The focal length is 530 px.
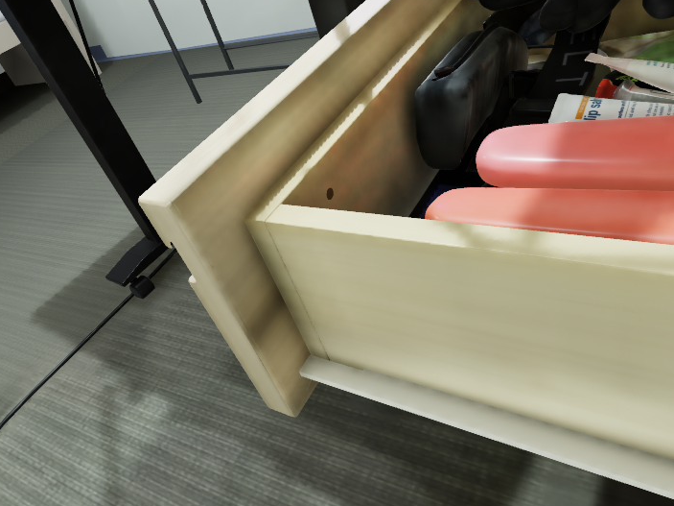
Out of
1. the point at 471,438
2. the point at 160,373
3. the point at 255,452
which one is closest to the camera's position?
the point at 471,438

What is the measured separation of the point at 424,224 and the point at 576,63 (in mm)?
194

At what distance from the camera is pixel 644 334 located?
0.155 meters

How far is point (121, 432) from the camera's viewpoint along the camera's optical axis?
3.279ft

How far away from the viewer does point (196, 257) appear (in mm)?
202

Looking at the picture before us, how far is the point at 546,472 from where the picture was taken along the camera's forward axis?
0.732 m

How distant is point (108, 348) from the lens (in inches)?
47.30

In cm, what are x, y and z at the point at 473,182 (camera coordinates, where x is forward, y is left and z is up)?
(30.4, -7.7, 4.0)

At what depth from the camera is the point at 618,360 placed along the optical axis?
167 mm

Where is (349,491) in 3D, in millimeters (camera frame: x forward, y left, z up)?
(789, -18, -350)

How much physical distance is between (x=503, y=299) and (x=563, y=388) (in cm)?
4.4

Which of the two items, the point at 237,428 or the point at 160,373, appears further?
the point at 160,373

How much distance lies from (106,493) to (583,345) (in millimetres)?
952

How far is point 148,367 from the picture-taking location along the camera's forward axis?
1116mm

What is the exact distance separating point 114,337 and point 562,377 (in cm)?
120.6

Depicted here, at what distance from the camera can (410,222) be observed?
0.184 metres

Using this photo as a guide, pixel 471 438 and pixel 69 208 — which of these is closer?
pixel 471 438
